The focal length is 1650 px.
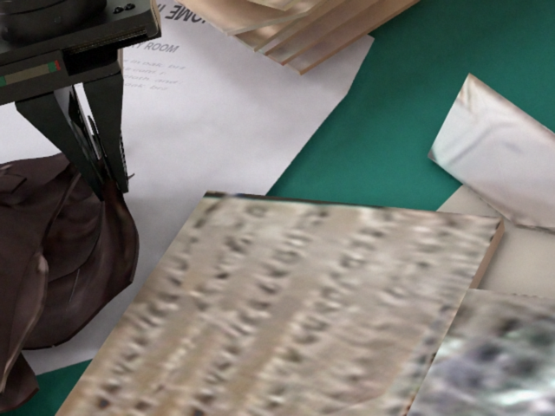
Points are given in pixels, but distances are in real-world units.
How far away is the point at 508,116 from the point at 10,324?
0.929 feet

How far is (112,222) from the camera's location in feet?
2.826

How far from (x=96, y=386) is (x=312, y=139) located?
21.6cm

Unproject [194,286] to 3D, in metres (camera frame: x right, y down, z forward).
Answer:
(-0.044, 0.041, 0.866)

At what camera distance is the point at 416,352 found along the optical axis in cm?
79.5

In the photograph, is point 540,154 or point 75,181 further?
point 75,181

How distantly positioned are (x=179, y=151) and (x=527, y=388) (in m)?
0.299

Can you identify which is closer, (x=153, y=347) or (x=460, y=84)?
(x=153, y=347)

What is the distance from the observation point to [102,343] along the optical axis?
2.841 feet

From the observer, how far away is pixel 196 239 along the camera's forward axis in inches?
35.20

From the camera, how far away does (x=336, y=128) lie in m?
0.962

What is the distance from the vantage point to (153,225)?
926 millimetres

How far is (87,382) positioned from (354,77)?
0.876ft

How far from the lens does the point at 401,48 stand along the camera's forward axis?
1.008 m

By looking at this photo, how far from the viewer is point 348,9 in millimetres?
993

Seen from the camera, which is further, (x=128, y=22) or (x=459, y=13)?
(x=459, y=13)

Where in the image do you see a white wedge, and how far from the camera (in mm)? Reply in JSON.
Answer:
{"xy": [524, 167], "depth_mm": 864}

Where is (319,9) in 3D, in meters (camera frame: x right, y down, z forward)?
(0.025, -0.118, 0.977)
